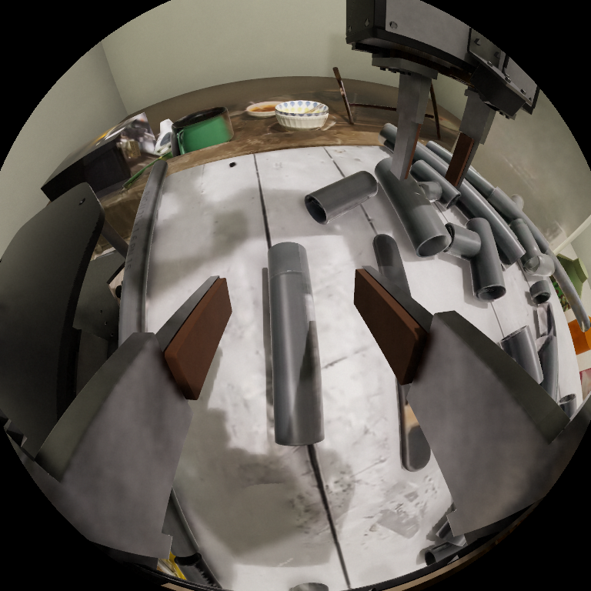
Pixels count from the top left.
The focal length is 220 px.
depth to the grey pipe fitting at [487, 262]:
5.2 inches.
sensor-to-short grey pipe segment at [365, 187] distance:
6.6 inches.
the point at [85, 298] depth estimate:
12.5 inches.
